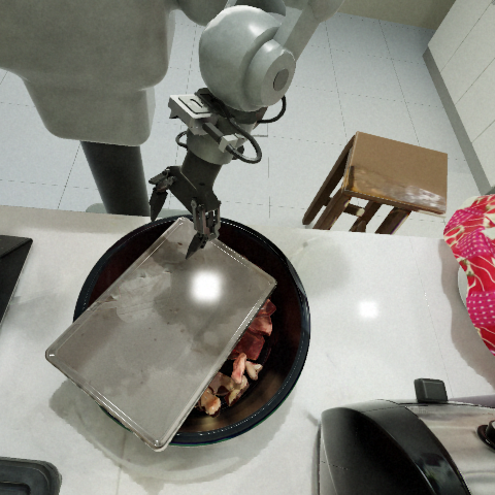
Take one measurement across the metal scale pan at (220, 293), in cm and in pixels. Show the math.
Real span ≈ 31.8 cm
Edge pixels: (100, 405), (231, 248)
Span in the image = √((231 - 100)² + (405 - 248)²) = 204 px
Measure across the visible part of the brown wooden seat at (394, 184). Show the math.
Real span ≈ 48.6 cm
Edge pixels: (324, 179), (447, 188)
Span in the image = √((447 - 324)² + (188 - 179)²) = 123 px
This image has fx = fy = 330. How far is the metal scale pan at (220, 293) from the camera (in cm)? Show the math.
Distance from the camera = focal length × real span / span in the image = 330 × 31.8 / 204 = 51.4 cm
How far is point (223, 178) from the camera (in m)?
1.969
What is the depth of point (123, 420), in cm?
45.5
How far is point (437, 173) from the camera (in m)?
1.161
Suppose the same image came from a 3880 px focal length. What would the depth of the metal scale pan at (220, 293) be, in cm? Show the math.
Distance from the camera = focal length × real span / span in the image = 3880 × 31.8 / 204 = 604.8 cm
